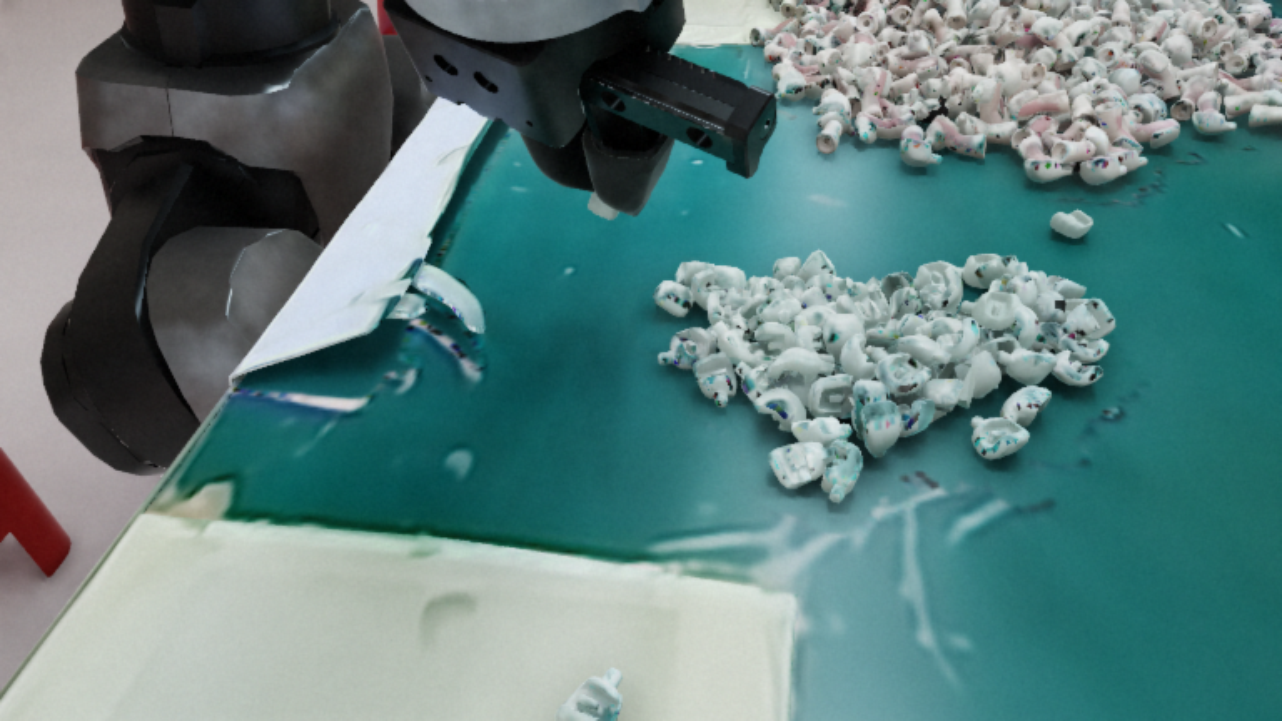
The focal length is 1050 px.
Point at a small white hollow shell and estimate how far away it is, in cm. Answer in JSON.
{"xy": [1005, 434], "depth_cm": 25.9}
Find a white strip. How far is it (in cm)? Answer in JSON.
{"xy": [398, 207], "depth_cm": 34.8}
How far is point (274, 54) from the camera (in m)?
0.453
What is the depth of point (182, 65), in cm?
44.5
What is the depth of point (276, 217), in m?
0.466
